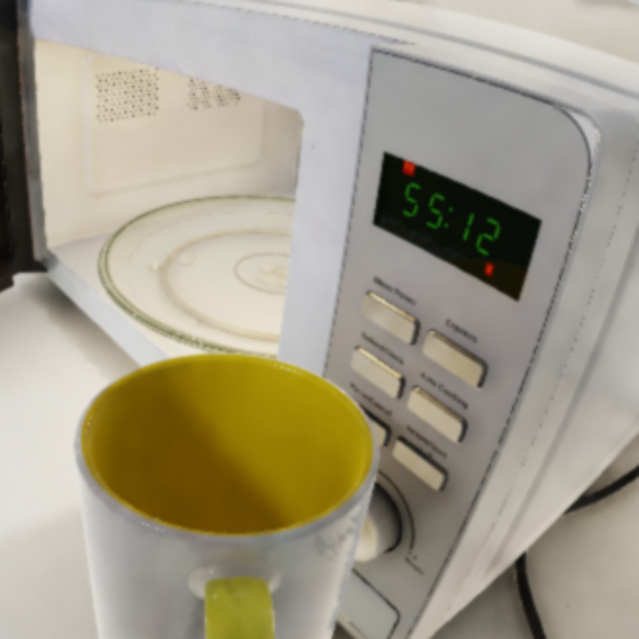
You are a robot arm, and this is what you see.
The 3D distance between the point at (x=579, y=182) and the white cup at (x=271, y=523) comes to 6 inches.
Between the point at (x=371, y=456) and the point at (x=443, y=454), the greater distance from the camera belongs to the point at (x=443, y=454).
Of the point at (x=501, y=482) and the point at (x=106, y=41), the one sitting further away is the point at (x=106, y=41).
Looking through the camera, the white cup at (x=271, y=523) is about 9 inches away.
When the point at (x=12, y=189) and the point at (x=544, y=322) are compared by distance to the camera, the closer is the point at (x=544, y=322).
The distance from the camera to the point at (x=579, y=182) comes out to 6 inches.
